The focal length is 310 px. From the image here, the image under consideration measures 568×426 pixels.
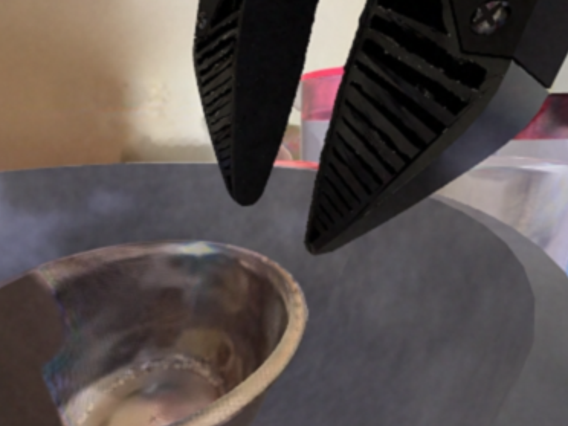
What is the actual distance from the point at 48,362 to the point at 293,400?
154 mm

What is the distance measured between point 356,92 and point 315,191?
0.023 metres

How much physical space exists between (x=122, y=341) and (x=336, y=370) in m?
0.152

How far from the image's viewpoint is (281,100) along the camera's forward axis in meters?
0.103

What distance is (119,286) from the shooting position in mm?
221

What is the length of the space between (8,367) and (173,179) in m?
0.179

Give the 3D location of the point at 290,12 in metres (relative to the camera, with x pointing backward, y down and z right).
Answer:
(-0.094, -0.058, 0.001)

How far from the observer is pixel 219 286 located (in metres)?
0.231

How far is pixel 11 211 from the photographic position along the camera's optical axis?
8.38 inches

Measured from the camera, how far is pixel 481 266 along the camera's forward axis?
122mm

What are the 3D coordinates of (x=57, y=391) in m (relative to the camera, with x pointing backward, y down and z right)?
(-0.171, 0.109, -0.139)

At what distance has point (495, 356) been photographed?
87 millimetres

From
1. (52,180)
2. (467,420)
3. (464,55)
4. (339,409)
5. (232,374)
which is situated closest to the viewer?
(464,55)

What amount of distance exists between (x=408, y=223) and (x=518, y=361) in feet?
0.405

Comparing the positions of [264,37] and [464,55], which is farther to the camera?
[264,37]

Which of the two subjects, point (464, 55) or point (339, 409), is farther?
point (339, 409)

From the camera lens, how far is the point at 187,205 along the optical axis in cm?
28.3

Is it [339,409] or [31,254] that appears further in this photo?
[31,254]

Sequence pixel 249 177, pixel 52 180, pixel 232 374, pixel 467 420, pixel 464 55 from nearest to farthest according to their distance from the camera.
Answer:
pixel 464 55, pixel 467 420, pixel 249 177, pixel 232 374, pixel 52 180

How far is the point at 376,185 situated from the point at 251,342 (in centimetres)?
17.2

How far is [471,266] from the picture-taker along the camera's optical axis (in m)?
0.130

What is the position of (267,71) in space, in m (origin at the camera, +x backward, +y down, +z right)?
(-0.095, -0.042, -0.006)

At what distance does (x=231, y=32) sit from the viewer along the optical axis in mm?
88
